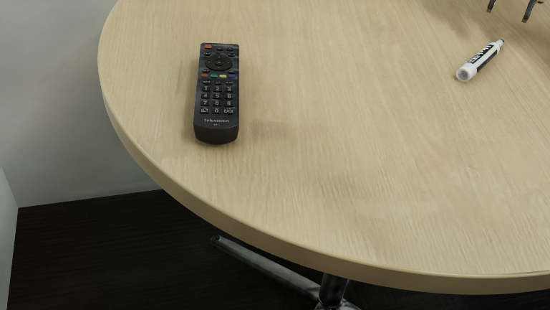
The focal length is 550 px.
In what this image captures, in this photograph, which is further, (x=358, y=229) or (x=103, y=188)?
(x=103, y=188)

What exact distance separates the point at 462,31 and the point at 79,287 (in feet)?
3.106

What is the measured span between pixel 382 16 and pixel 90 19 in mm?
580

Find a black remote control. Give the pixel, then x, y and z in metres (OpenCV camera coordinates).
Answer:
(218, 120), at (-0.057, -0.035, 0.551)

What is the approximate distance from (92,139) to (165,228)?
27.7cm

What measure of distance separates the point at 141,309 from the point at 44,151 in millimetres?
423

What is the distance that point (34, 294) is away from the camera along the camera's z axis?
3.910ft

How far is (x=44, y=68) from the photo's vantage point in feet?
3.622

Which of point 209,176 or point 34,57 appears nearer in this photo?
point 209,176

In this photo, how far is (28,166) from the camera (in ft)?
4.186

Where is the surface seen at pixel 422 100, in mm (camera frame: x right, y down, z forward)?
(173, -63, 643)

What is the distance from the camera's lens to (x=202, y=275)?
1255mm

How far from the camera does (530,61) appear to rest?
0.723m

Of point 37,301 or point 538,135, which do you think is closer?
point 538,135

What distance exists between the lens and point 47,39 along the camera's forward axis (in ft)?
3.484

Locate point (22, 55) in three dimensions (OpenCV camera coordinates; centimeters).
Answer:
(-49.4, -19.4, 107.2)

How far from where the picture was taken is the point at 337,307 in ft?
3.840

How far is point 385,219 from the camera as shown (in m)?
0.505

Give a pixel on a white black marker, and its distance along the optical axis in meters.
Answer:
[465,69], 0.665 meters
